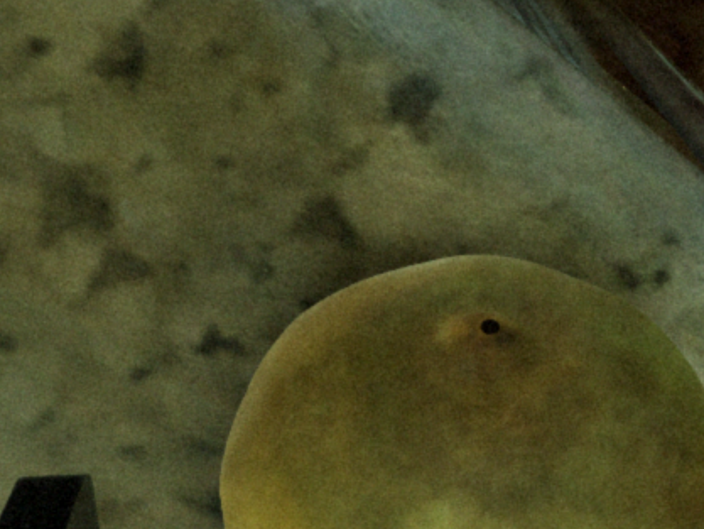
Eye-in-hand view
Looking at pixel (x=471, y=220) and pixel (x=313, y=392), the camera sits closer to pixel (x=313, y=392).
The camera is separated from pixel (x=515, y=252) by 15.4cm.
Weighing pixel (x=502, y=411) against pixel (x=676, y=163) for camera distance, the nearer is pixel (x=502, y=411).
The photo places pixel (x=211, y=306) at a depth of 15.8cm.
